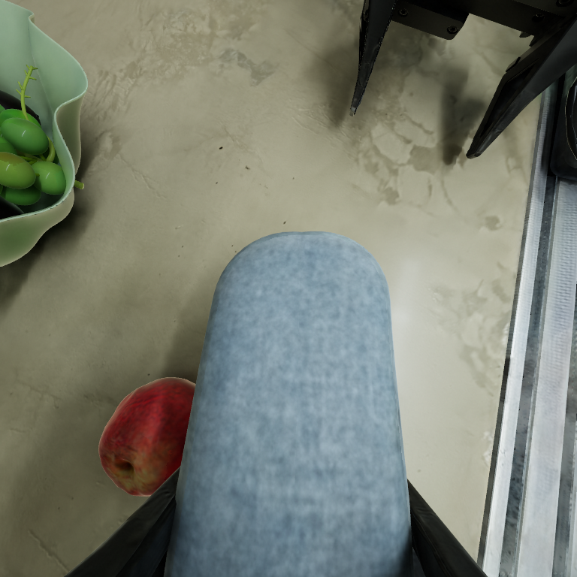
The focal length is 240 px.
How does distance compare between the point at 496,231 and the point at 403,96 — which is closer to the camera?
the point at 496,231

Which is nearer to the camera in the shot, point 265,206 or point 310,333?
point 310,333

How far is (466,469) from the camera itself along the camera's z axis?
0.515 feet

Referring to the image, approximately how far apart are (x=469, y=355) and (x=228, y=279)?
0.590ft

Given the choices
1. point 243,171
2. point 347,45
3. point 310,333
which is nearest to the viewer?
point 310,333

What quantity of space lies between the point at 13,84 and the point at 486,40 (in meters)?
0.413

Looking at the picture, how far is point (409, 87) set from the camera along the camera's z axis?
0.221 metres

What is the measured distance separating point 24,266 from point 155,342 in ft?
0.409

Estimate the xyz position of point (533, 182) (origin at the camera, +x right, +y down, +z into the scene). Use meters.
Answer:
(0.203, -0.088, 0.202)

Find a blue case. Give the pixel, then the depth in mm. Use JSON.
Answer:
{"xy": [316, 354], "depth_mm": 67}

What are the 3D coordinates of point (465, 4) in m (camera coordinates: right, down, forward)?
(0.119, -0.191, 0.163)

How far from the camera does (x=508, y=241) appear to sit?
0.189m

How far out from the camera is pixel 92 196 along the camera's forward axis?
7.99 inches

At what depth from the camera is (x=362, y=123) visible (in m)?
0.214

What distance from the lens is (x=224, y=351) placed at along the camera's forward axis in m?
0.071

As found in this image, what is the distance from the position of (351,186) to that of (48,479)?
29.9cm

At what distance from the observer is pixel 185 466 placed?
0.209 feet

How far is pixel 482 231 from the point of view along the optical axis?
19.1cm
